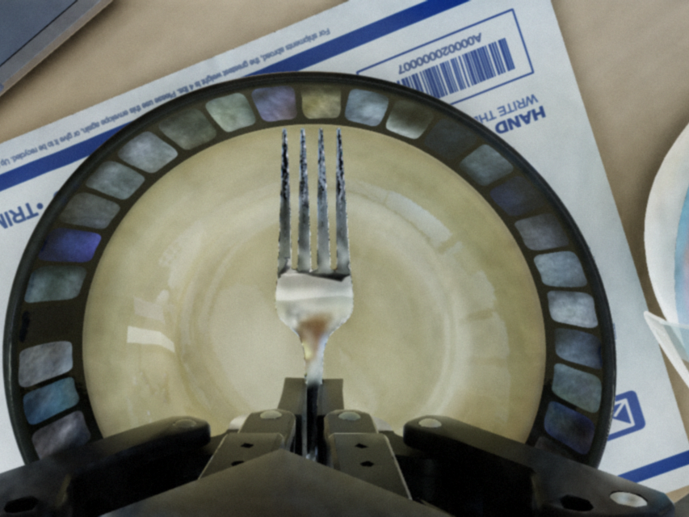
Input: How far into the scene is pixel [273, 503], counting from the camera? Reply in plain English.
Output: Roughly 5.8 centimetres from the viewpoint.
Input: need distance pixel [619, 360] to the silver fork at [324, 299]
Reply in plain English.
Output: Close to 14.7 centimetres.
Input: For this image, determine the depth of the silver fork at [324, 299]. Reply in plain English.
Output: Roughly 20.0 centimetres.
Input: Pixel [29, 287] or pixel [397, 405]: which one is nearer the camera? Reply in plain English.
Output: Pixel [29, 287].
Input: How far is it from pixel [181, 96] over to pixel [29, 287]? Reply in plain English.
Output: Somewhere around 7.9 centimetres.
Input: checking depth order, pixel [181, 96] or pixel [619, 360] nearer the camera? Reply in plain English.
Output: The closer one is pixel [181, 96].
Input: If I'm looking through this camera, how far away is pixel [54, 308]? Reply in plain English.
Output: Close to 22.2 centimetres.
